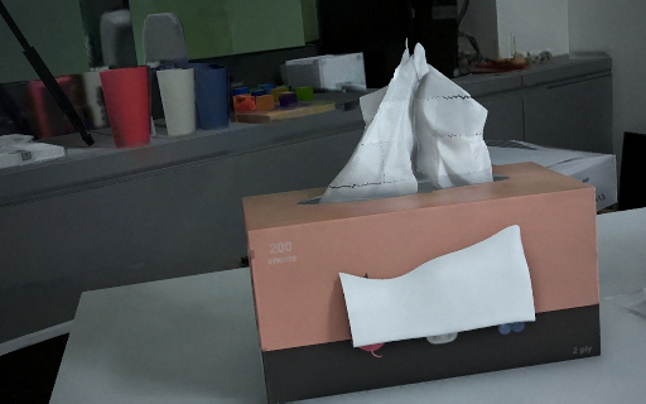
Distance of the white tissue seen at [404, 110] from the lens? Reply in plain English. The depth is 60.6 centimeters.
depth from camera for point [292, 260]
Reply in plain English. I'd say 54.7 centimeters.
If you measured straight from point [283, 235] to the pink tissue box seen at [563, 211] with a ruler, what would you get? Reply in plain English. Around 18.9 centimeters.
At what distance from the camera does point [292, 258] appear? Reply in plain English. Depth: 54.7 centimeters.
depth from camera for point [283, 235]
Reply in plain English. Depth: 54.3 centimeters.
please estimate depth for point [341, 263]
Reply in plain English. Roughly 55.2 centimeters from the viewpoint.
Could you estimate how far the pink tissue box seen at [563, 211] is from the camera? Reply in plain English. 56.5 centimeters from the camera.
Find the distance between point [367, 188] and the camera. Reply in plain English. Approximately 59.7 centimeters.
